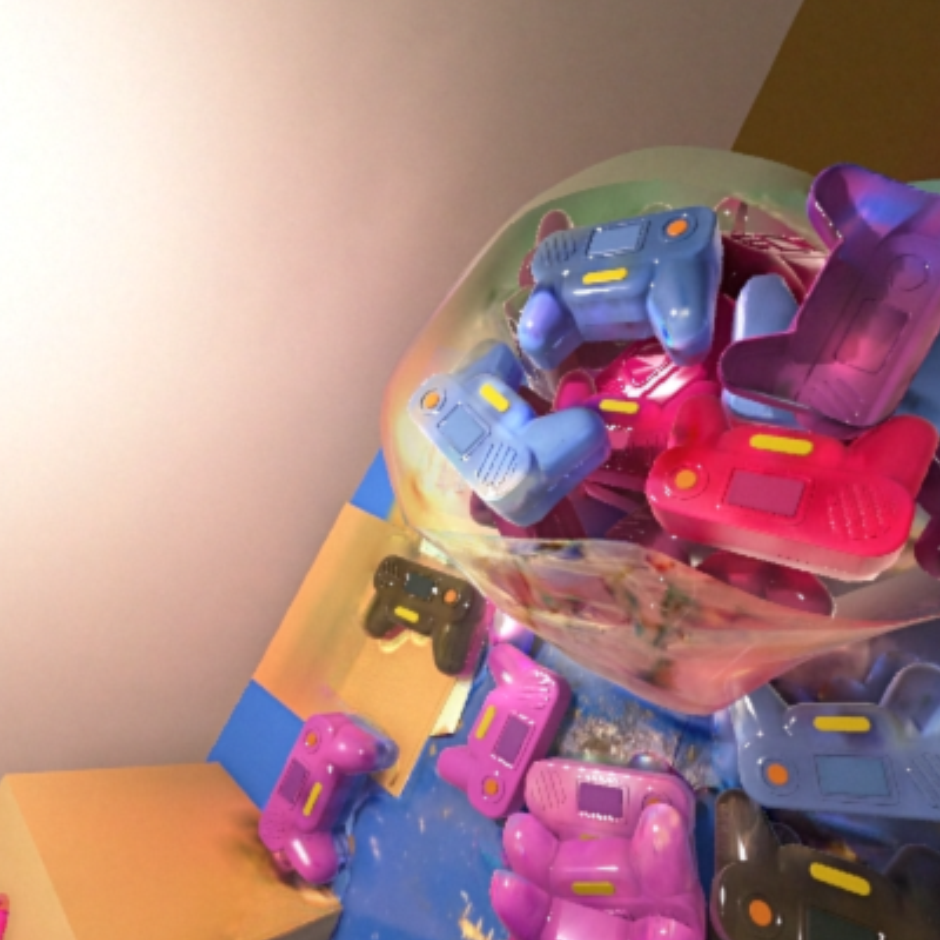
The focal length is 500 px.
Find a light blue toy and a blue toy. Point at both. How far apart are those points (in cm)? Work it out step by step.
Light blue toy: pixel (840, 767), depth: about 26.1 cm
Blue toy: pixel (546, 468), depth: about 26.0 cm
Offset across the image: about 22.0 cm
Depth offset = 26.1 - 26.0 = 0.1 cm
Straight-line distance = sqrt(offset across the image^2 + depth offset^2) = sqrt(22.0^2 + 0.1^2) = 22.0 cm
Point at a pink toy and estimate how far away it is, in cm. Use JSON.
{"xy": [804, 518], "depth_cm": 21.2}
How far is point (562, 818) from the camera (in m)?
0.327
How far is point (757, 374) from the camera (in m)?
0.250
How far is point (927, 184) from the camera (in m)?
0.887
